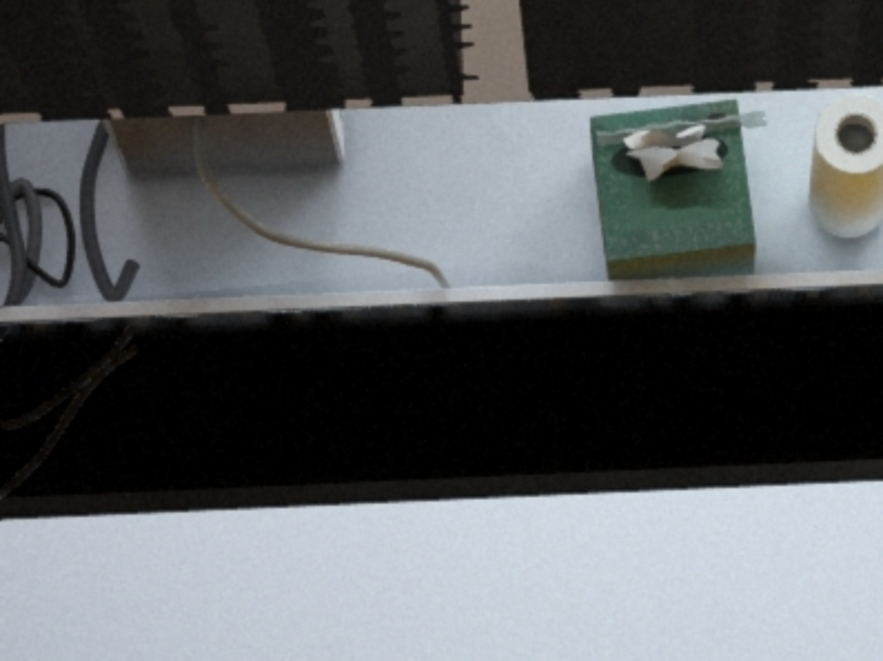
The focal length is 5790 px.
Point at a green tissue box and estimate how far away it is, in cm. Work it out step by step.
Location: (664, 158)
Opposite edges: (596, 194), (749, 187)
Apparent size = sqrt((749 - 596)^2 + (194 - 187)^2) = 153 px
True size: about 11.9 cm
Depth = focal length * true size / apparent size = 5790 * 11.9 / 153 = 450.3 cm
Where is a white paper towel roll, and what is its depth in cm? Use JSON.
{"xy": [848, 120], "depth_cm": 441.5}
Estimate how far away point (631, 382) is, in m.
4.891
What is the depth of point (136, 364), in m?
4.712
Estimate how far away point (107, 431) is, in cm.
498.5
